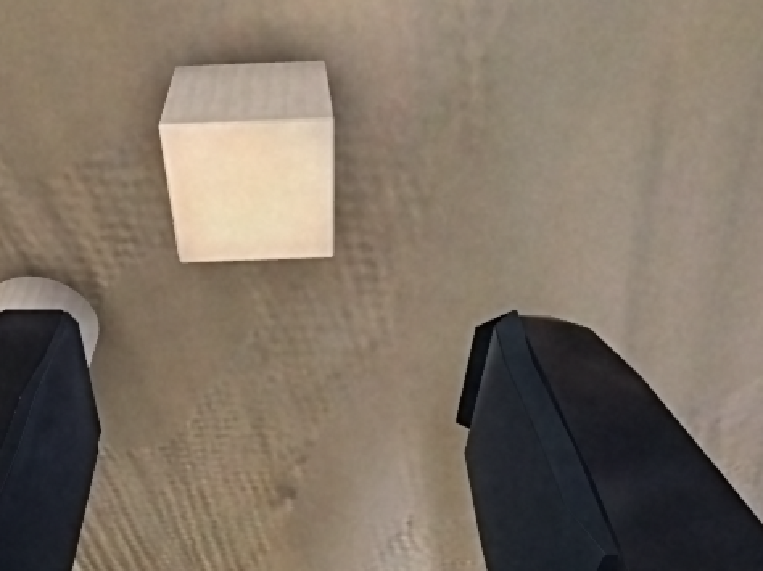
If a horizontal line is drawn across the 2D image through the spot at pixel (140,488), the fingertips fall above it.
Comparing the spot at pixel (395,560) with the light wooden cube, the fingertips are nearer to the light wooden cube.
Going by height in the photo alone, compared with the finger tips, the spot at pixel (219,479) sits lower.
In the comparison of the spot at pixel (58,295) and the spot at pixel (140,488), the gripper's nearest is the spot at pixel (58,295).
